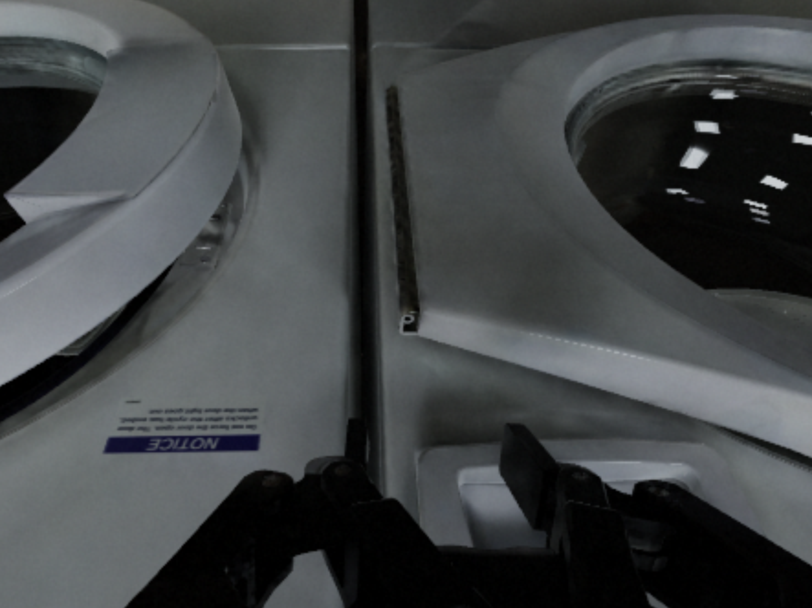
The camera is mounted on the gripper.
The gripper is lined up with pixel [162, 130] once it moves 13.5 centimeters left and 13.1 centimeters up.
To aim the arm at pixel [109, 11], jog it 23.0 centimeters left and 25.1 centimeters up.
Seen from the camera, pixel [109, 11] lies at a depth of 35.5 centimeters.
